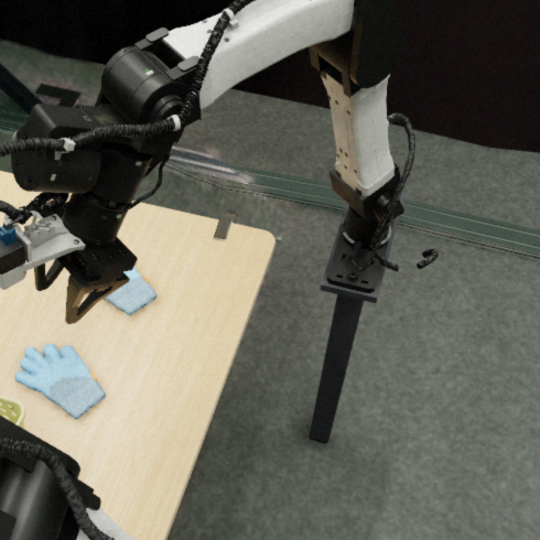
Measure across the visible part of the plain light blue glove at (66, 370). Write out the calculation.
Real span ≈ 7.8 cm
Endpoints: (48, 399), (77, 353)
Apparent span = √((77 − 48)² + (399 − 353)²) = 54 px
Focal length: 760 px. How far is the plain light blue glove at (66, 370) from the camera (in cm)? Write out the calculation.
Depth = focal length × real span / apparent span = 760 × 7.8 / 54 = 109.8 cm
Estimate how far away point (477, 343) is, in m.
1.753
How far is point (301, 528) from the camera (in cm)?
153.9
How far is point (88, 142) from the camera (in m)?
0.641
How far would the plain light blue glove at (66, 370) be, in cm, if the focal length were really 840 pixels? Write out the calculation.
Depth = focal length × real span / apparent span = 840 × 7.8 / 54 = 121.3 cm
